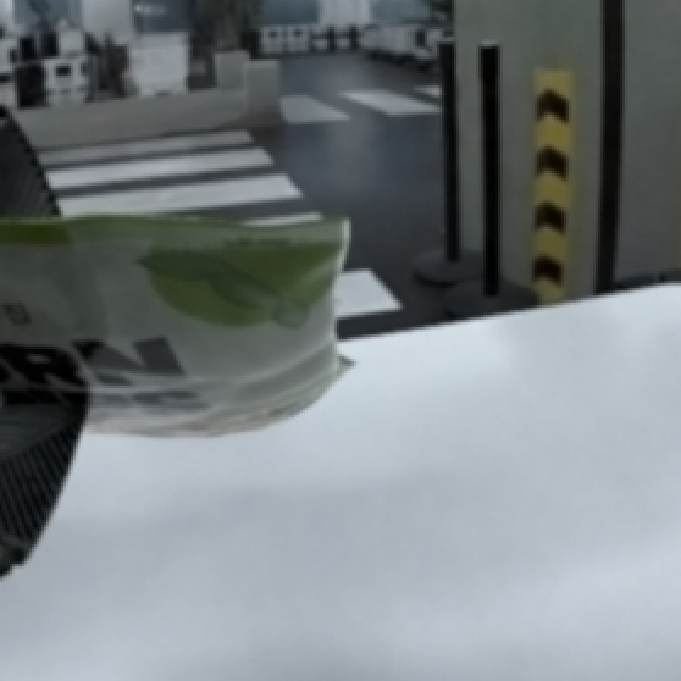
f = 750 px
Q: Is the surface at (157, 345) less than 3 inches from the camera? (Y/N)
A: N
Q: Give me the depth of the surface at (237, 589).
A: ~14.8 inches
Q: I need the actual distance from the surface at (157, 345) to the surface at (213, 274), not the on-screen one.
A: ~1.0 inches
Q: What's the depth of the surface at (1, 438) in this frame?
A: ~6.2 inches
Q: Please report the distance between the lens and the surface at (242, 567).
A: ~15.4 inches
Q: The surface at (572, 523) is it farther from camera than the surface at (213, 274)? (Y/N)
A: Y
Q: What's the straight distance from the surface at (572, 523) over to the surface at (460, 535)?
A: ~2.5 inches
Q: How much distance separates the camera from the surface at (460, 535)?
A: ~16.0 inches
